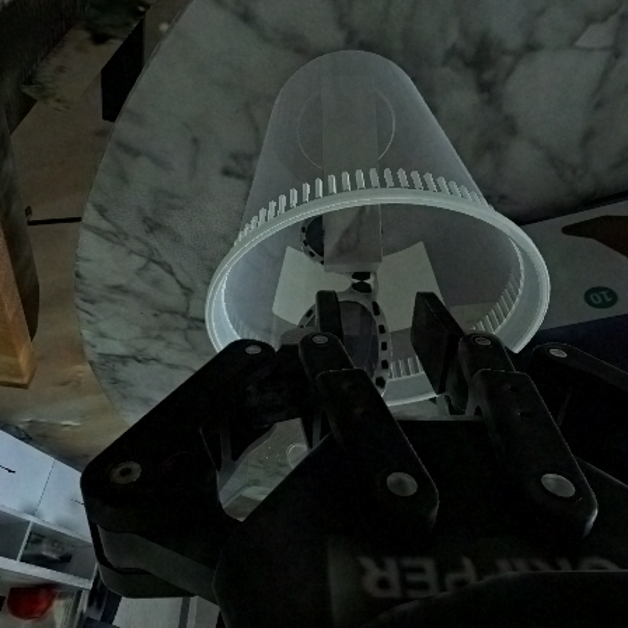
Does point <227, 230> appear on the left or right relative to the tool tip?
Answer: Left
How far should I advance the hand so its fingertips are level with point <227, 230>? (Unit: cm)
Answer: Roughly 14.7 cm
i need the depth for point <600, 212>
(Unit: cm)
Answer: Roughly 26.5 cm
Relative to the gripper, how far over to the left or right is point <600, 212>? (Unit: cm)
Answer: 15.3 cm right
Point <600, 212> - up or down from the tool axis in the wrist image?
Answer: Up
